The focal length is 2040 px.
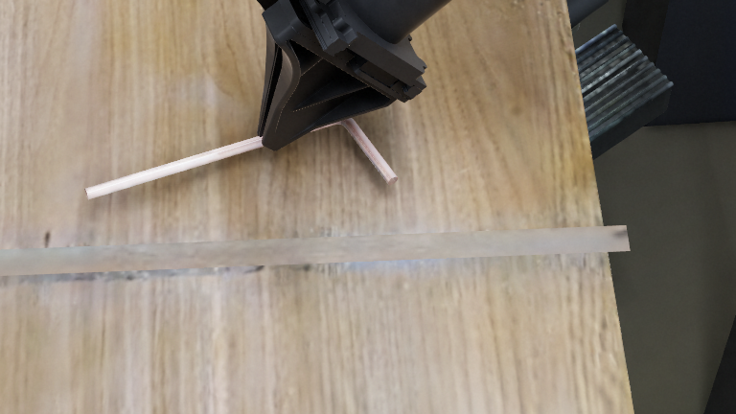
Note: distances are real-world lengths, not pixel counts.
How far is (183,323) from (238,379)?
0.044 metres

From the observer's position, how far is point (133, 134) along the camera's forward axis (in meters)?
1.123

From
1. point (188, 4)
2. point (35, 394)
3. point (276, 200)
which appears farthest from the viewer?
point (188, 4)

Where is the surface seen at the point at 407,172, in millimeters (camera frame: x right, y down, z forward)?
(22, -19, 1112)

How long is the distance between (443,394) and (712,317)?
3.567 ft

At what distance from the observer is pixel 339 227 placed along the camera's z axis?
109.1 centimetres

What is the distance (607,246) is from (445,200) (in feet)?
0.297

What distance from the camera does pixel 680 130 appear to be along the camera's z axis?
220.8 cm

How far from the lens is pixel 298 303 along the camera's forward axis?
1.065m

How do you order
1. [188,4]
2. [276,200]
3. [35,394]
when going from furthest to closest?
[188,4], [276,200], [35,394]

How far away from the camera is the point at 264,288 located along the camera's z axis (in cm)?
106.9

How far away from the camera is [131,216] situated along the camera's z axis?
1093 mm

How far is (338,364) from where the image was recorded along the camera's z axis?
3.427 feet

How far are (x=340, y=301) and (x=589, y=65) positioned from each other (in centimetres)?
78.5

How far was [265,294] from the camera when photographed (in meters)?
1.067

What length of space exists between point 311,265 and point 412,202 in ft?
0.221

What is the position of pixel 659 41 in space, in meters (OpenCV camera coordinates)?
(0.299, -0.169, 2.089)

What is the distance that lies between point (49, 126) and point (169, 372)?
0.560ft

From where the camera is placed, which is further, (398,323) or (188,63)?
(188,63)

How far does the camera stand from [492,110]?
1.136 metres

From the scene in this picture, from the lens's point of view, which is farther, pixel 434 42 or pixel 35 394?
pixel 434 42

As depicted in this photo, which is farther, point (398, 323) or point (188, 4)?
point (188, 4)

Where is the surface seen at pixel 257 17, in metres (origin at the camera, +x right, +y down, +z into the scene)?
(-0.063, -0.109, 1.170)
